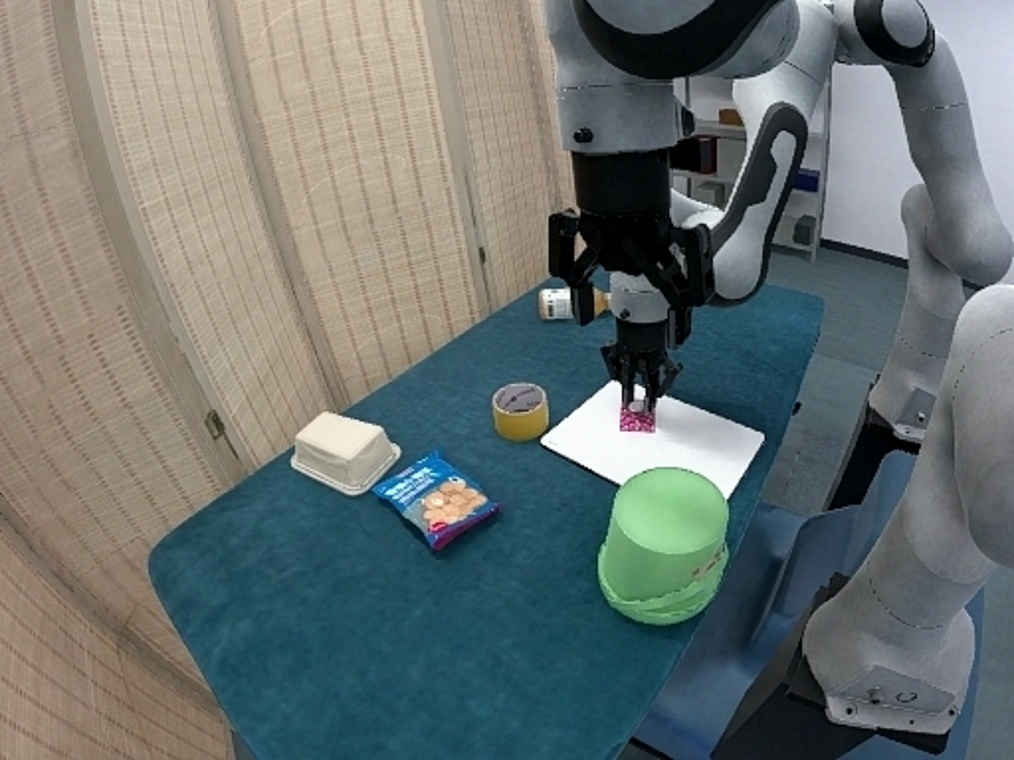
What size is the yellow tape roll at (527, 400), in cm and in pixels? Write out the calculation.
True size ≈ 8.0 cm
Edge pixels: (494, 415), (546, 408)
Size in the image = sqrt((546 - 494)^2 + (415 - 408)^2) = 52 px
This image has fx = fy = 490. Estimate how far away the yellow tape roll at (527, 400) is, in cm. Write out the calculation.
Depth = focal length * true size / size in the image = 490 * 8.0 / 52 = 75.4 cm
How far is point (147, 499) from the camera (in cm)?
69.4
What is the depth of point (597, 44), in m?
0.204
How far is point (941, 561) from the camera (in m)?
0.243
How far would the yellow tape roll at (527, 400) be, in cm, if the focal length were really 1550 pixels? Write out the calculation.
Depth = focal length * true size / size in the image = 1550 * 8.0 / 52 = 238.5 cm
